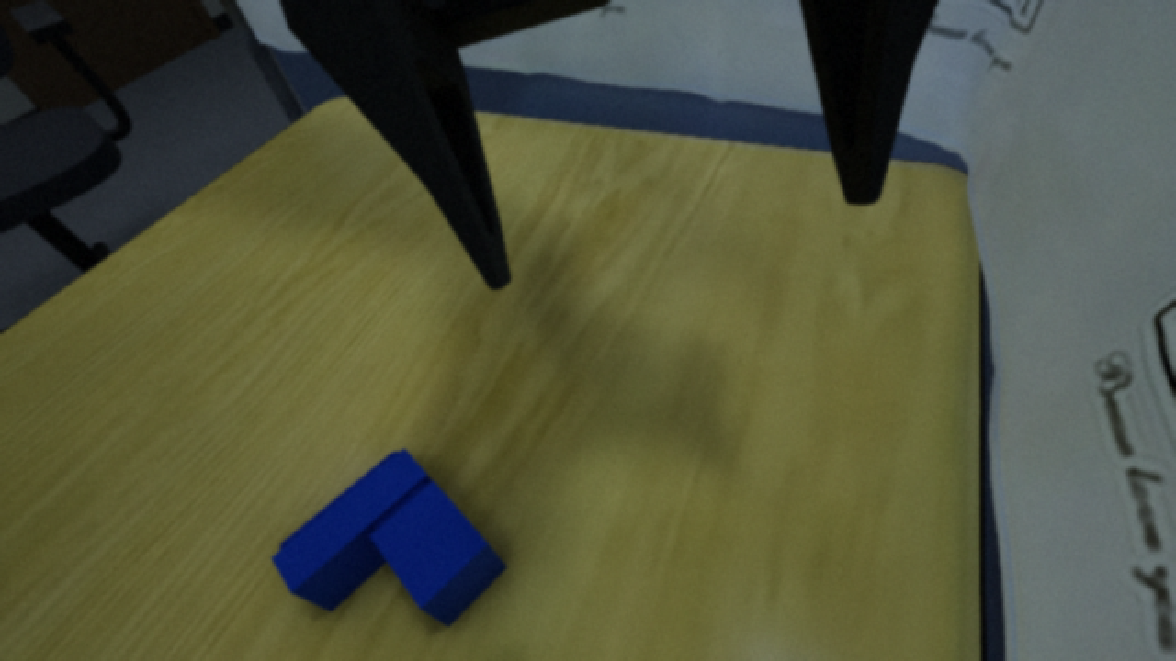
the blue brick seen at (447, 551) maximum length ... 5.1 centimeters
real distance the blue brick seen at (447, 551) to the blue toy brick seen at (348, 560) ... 4.7 centimeters
